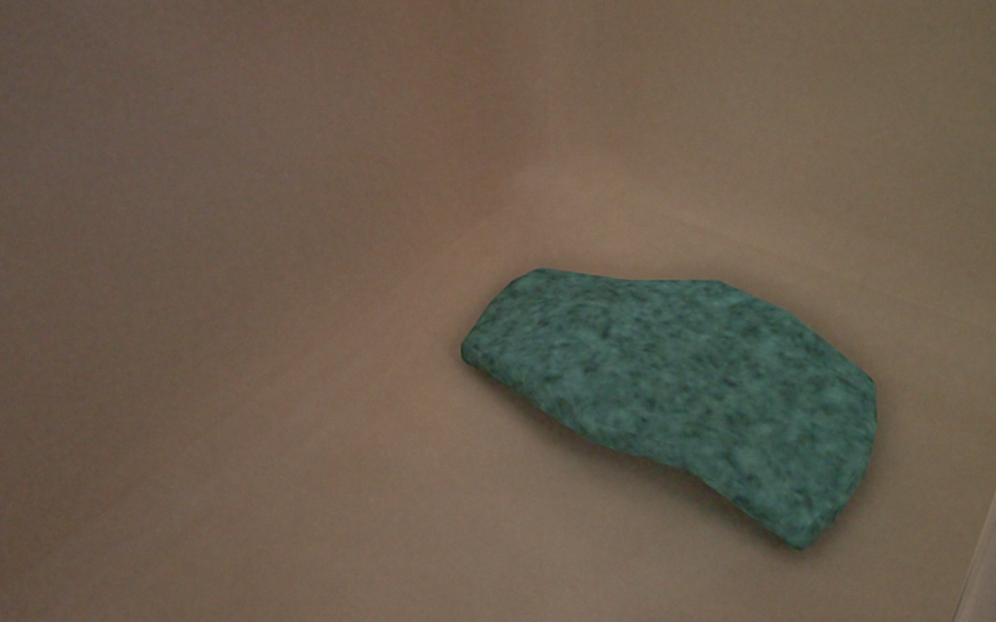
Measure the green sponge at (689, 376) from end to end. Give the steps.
True size ≈ 9.5 cm
Edges: (509, 282), (866, 469)
Size in the image = √((866 - 509)² + (469 - 282)²) = 403 px
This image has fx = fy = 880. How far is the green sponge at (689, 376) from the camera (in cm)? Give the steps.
Depth = focal length × true size / size in the image = 880 × 9.5 / 403 = 20.7 cm
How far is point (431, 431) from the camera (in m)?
0.202
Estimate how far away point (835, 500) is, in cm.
17.8
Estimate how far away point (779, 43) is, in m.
0.217
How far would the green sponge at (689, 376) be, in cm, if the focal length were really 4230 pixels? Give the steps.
Depth = focal length × true size / size in the image = 4230 × 9.5 / 403 = 99.7 cm
